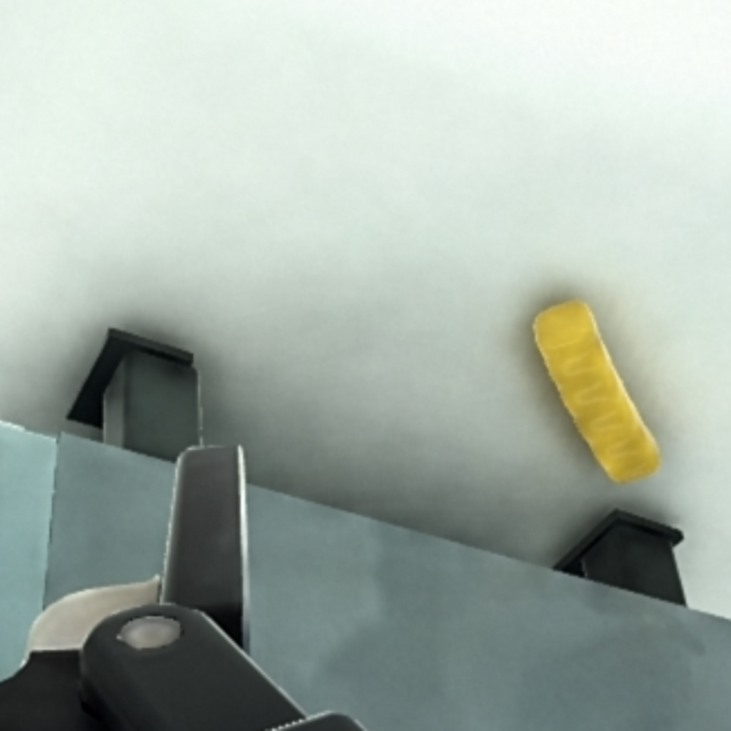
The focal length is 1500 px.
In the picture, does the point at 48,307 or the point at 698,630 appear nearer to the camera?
the point at 48,307

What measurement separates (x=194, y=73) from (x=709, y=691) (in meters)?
0.17

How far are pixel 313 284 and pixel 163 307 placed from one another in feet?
0.10

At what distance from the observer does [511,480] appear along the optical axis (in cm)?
35.7

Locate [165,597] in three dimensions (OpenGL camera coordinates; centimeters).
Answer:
(-1.8, -2.0, -13.2)

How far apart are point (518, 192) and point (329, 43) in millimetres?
51

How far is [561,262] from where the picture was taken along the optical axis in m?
0.31

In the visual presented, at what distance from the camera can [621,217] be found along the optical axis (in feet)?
0.98

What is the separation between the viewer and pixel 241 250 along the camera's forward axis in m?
0.30

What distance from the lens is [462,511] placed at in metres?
0.36

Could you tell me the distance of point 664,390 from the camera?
337 millimetres

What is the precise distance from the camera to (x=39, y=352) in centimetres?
31.5

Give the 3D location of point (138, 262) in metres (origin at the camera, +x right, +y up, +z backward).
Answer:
(-0.046, 0.021, -0.299)

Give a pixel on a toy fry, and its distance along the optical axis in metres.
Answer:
[599, 419], 0.327 metres

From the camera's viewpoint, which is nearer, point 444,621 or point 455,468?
point 444,621

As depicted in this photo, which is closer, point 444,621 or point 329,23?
point 329,23

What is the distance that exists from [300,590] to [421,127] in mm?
91

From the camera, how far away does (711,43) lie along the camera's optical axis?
27.1 cm
